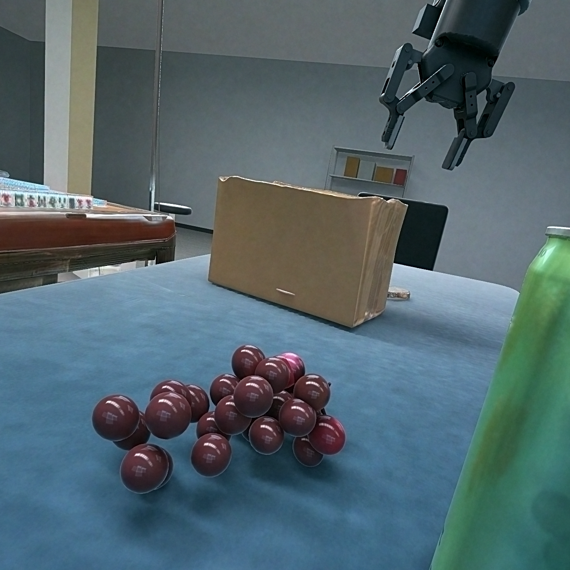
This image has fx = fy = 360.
1. Estimate the camera's range to the dark red grapes seen at <286, 394>.
206mm
2. Order the brown cardboard box seen at <310, 256> and point <140, 463> by distance to the camera: which is closest?
Point <140, 463>
3. Give me the depth of point <541, 311>.
98mm
